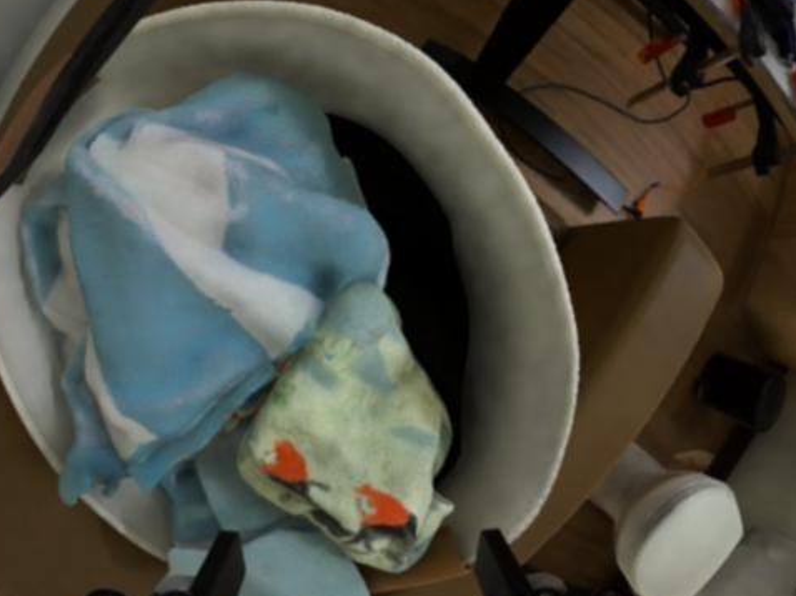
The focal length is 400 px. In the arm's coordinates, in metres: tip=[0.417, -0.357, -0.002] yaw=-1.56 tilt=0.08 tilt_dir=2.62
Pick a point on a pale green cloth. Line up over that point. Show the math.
Pale green cloth: pixel (347, 466)
Where the gripper would land: (362, 437)
Gap right in the picture ≈ -0.008 m
Gap up in the picture ≈ -0.011 m
Picture right, in the arm's axes = (cos(yaw), sin(yaw)) = (cos(-1.56), sin(-1.56)) = (0.011, -1.000)
Picture up, in the arm's axes = (-sin(yaw), cos(yaw)) = (1.000, 0.011)
Move = gap right · picture right + gap up · picture up = -0.008 · (0.011, -1.000) + (-0.011) · (1.000, 0.011) = (-0.011, 0.008) m
Target = tip + move = (0.417, -0.357) + (-0.011, 0.008) = (0.406, -0.349) m
Distance to move = √((-0.011)² + 0.008²) = 0.014 m
Already lined up (within 0.02 m)? 0.014 < 0.02, so yes
